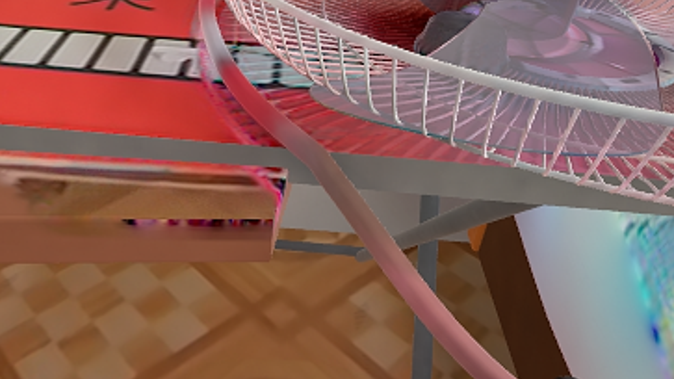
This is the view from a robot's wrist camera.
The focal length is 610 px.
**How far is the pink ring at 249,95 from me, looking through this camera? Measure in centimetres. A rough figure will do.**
27 cm

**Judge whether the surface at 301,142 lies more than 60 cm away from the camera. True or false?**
false

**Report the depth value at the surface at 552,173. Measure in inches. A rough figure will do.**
8 in

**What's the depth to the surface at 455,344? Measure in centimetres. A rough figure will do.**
22 cm

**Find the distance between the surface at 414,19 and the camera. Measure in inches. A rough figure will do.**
15 in

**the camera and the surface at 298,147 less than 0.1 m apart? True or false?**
false

